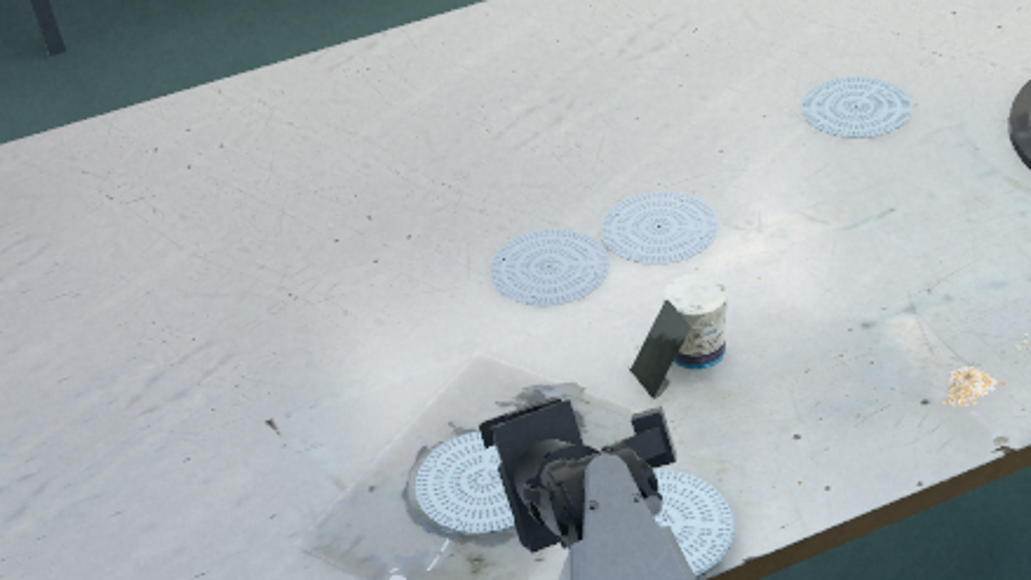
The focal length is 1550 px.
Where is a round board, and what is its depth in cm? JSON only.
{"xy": [686, 235], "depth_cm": 167.0}
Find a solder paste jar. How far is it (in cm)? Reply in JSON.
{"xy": [708, 308], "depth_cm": 146.6}
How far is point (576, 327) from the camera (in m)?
1.578
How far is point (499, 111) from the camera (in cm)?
188.6
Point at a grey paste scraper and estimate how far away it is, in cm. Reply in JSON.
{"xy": [654, 374], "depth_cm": 148.7}
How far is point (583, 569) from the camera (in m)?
1.002
